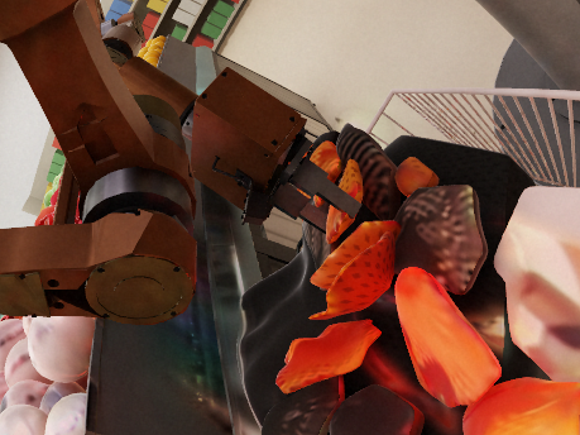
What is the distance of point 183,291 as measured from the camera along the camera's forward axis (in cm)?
22.9

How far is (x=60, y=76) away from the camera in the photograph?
0.19 metres

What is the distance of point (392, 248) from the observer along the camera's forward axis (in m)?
0.40

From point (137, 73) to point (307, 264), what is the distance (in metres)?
0.29

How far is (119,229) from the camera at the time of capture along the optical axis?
21.5 cm

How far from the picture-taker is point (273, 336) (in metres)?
0.52

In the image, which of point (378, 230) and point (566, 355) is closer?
point (566, 355)

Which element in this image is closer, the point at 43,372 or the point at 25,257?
the point at 25,257

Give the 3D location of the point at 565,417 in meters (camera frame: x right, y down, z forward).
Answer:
(0.151, 0.112, 0.212)

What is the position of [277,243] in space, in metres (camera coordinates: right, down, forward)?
(-0.024, 0.048, 0.881)

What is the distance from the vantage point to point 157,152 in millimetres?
250

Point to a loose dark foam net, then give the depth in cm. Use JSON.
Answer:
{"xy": [435, 248], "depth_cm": 36.8}

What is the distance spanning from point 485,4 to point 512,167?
331 millimetres

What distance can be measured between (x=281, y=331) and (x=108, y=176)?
0.33m

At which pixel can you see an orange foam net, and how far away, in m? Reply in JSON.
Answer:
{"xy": [349, 292], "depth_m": 0.373}

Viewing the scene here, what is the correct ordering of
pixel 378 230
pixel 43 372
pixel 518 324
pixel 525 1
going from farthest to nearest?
1. pixel 525 1
2. pixel 43 372
3. pixel 378 230
4. pixel 518 324

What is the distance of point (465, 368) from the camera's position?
0.30 metres

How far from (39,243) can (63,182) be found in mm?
52

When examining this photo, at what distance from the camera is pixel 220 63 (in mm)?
2180
